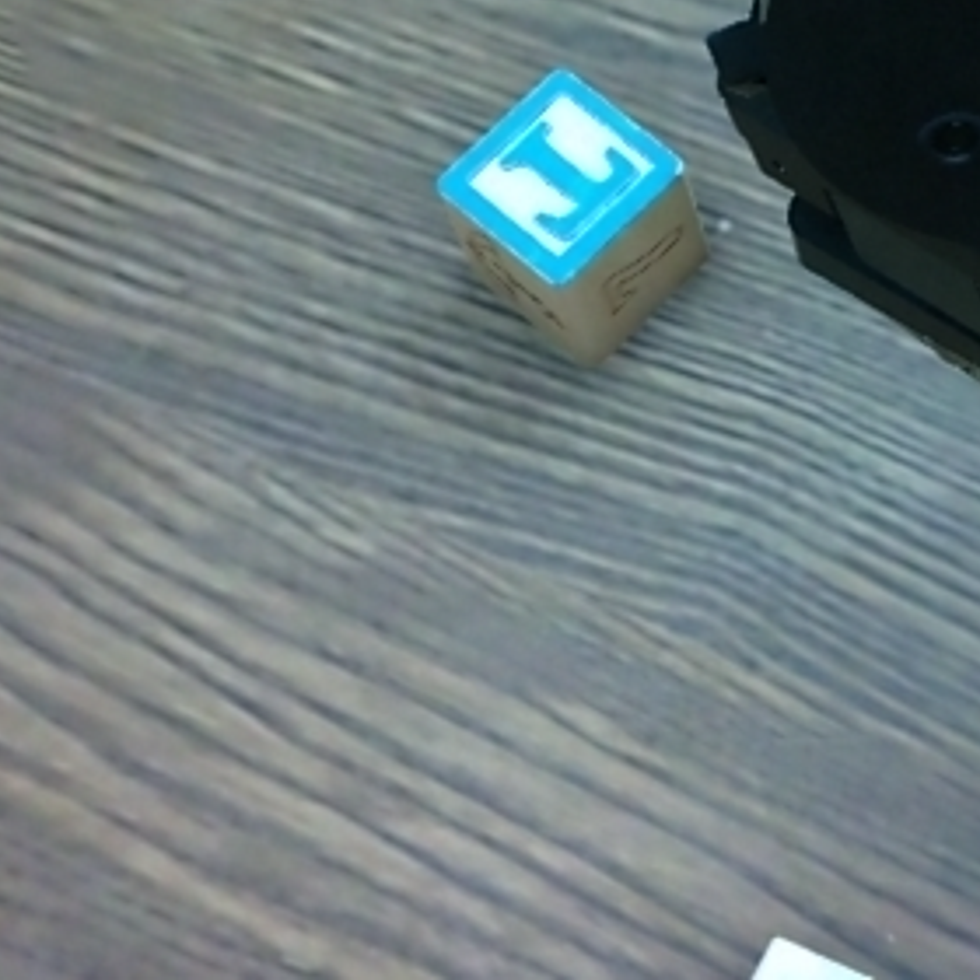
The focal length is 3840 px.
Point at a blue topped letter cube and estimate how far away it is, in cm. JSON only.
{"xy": [621, 239], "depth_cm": 62.1}
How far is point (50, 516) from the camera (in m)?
0.638
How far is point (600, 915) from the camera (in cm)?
59.2
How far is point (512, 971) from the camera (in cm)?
58.9
